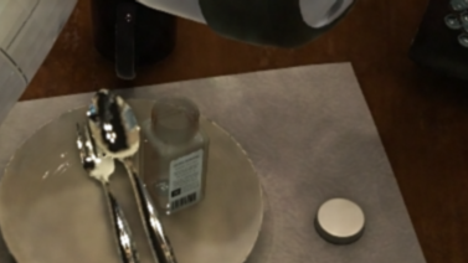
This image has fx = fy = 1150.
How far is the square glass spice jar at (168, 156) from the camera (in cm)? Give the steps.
Actual size ≈ 5.9 cm
Edge pixels: (139, 156), (208, 156)
Size in the image = 208 − 139 = 69 px
Depth = focal length × actual size ÷ size in the image = 1150 × 5.9 ÷ 69 = 98.3 cm
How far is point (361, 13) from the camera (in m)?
1.129
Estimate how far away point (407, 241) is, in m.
0.982
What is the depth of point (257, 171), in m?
1.013
